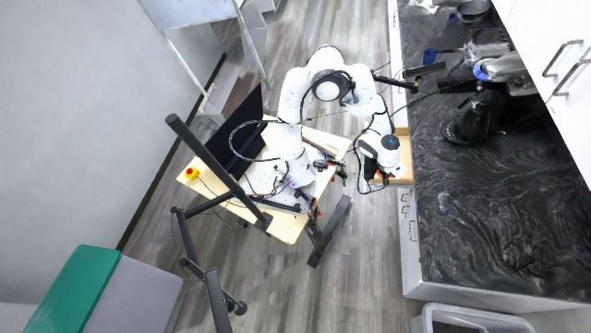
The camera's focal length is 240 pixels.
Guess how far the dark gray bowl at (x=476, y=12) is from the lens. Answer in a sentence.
The camera is 1731 millimetres from the dark gray bowl at (x=476, y=12).
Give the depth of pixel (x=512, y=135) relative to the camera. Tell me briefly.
Approximately 1179 millimetres.
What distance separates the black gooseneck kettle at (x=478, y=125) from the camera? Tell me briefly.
About 1108 millimetres.
